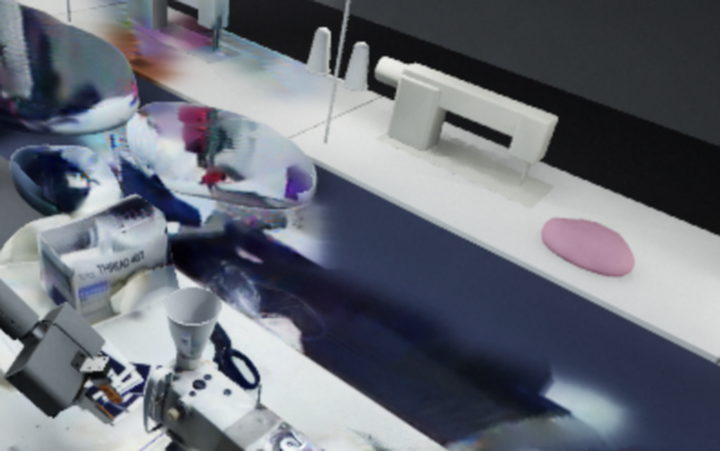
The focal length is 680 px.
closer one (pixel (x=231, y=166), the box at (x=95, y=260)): The box at (x=95, y=260)
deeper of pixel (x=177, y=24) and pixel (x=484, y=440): Pixel (x=177, y=24)
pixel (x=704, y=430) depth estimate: 1.28 meters
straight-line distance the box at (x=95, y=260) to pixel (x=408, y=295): 0.64 meters
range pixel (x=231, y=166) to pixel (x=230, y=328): 0.48 meters
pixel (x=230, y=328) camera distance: 1.25 meters
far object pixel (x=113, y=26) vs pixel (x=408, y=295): Pixel (x=113, y=26)
